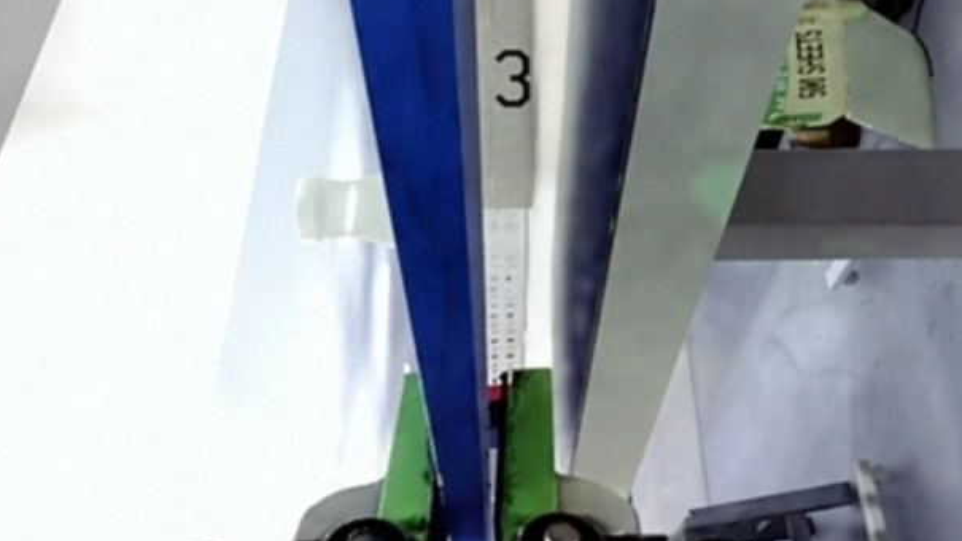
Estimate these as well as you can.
forward reach from fingertips to the off-white rectangular block at pixel [514, 27]	33.0 centimeters
the off-white rectangular block at pixel [514, 27] lateral side relative to the gripper	right
